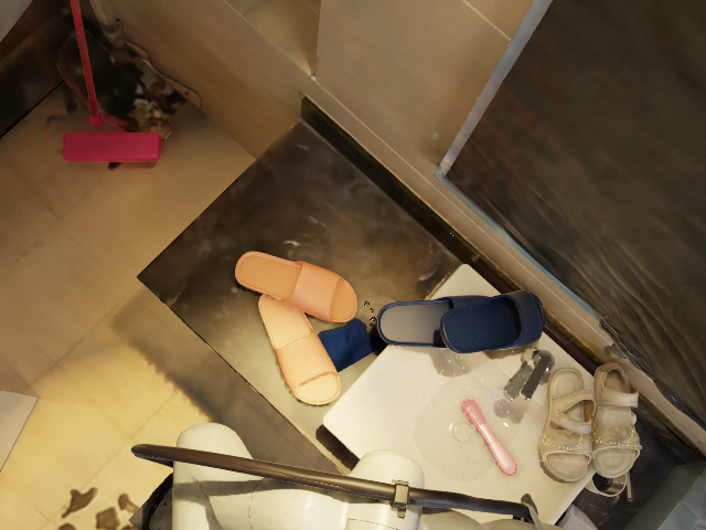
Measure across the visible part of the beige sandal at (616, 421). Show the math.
Real size ≈ 21.7 cm
Edge pixels: (616, 363), (616, 476)
Size in pixels = 476 - 363 = 113 px
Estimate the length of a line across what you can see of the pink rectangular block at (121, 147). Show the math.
Real size ≈ 27.3 cm
Edge pixels: (63, 147), (162, 147)
Size in pixels = 162 - 63 = 99 px
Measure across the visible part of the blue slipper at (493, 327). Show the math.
Real size ≈ 10.0 cm
Edge pixels: (487, 299), (498, 349)
Size in pixels = sqrt((498 - 487)^2 + (349 - 299)^2) = 51 px
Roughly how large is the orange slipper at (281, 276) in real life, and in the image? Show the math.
Real size ≈ 27.0 cm
Edge pixels: (239, 258), (357, 308)
Size in pixels = sqrt((357 - 239)^2 + (308 - 258)^2) = 128 px
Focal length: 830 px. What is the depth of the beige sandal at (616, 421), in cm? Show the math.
Distance = focal length * real size / size in pixels = 830 * 21.7 / 113 = 159.4 cm
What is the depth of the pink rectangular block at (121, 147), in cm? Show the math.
Distance = focal length * real size / size in pixels = 830 * 27.3 / 99 = 228.9 cm
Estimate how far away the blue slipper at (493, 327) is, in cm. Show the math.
Distance = focal length * real size / size in pixels = 830 * 10.0 / 51 = 162.7 cm
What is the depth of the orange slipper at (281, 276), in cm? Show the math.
Distance = focal length * real size / size in pixels = 830 * 27.0 / 128 = 175.1 cm
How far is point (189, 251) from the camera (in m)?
1.783
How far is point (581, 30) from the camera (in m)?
0.886
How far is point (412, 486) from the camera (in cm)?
114.7
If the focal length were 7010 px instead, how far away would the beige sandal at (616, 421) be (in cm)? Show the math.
Distance = focal length * real size / size in pixels = 7010 * 21.7 / 113 = 1346.2 cm
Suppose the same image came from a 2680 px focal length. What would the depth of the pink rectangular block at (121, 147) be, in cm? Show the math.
Distance = focal length * real size / size in pixels = 2680 * 27.3 / 99 = 739.0 cm
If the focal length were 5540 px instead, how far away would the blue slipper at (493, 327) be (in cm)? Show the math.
Distance = focal length * real size / size in pixels = 5540 * 10.0 / 51 = 1086.3 cm
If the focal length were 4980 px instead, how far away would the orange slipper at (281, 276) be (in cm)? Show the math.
Distance = focal length * real size / size in pixels = 4980 * 27.0 / 128 = 1050.5 cm
